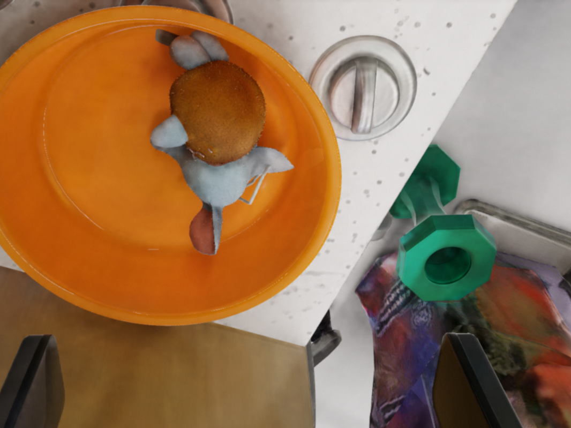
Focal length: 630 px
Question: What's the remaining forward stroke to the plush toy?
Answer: 115 mm

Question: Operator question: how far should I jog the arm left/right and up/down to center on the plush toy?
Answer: left by 15 mm, then up by 9 mm

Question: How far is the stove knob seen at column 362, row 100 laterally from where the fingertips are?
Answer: right by 57 mm

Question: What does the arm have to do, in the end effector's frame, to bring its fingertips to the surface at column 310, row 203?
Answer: right by 33 mm, then down by 38 mm, then forward by 136 mm

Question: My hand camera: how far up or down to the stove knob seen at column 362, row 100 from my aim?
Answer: up by 4 mm

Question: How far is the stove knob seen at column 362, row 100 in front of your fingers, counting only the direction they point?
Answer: 157 mm

